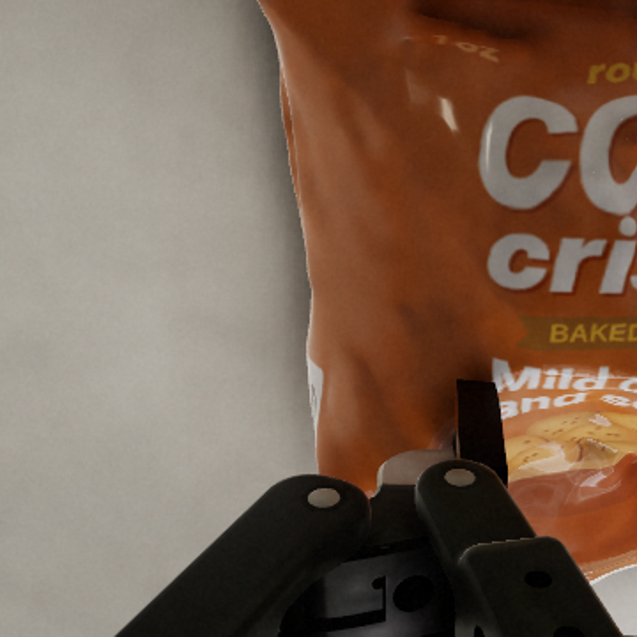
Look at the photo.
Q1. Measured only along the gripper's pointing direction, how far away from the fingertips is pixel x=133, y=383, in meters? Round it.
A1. 0.04 m.

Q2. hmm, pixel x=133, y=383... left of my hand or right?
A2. Easy: left.

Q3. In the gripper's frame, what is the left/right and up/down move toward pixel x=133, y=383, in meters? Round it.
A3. Go 0.10 m left and 0.01 m down.

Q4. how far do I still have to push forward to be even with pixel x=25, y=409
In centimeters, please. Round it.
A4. It's 4 cm.

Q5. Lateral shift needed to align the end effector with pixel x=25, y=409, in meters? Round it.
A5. Should be 0.13 m left.

